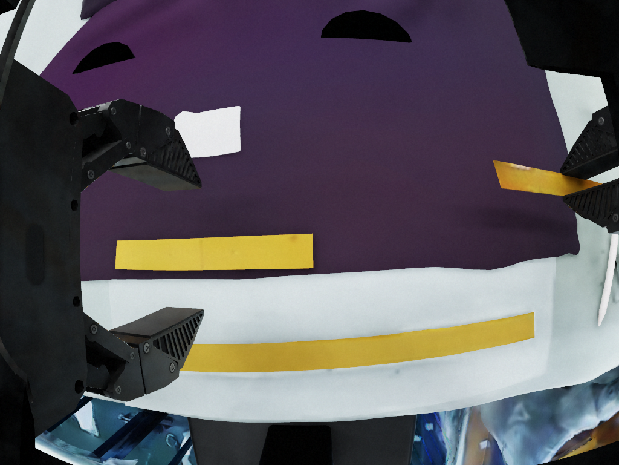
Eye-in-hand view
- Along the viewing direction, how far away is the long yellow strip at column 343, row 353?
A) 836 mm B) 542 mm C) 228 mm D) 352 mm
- C)
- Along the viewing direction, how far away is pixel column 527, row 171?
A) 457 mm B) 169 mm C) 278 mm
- B)
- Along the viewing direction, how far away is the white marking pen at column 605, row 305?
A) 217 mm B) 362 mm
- A)
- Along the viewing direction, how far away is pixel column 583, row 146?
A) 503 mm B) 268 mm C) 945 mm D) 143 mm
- D)
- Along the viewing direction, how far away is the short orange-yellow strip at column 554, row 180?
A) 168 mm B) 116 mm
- A)
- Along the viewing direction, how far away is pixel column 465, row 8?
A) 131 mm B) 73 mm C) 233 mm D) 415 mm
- C)
